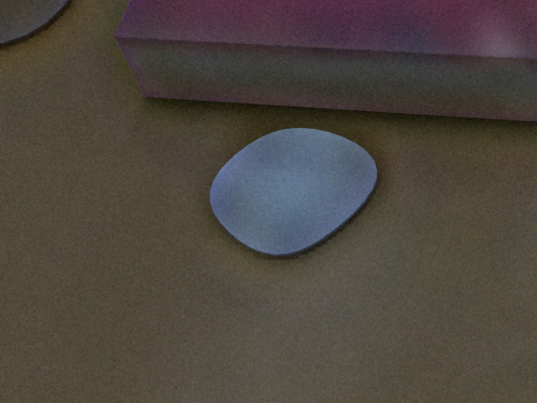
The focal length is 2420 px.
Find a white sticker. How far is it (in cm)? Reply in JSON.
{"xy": [264, 211], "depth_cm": 52.7}
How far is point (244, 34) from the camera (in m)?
0.535
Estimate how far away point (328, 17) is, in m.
0.532
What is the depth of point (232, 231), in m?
0.526
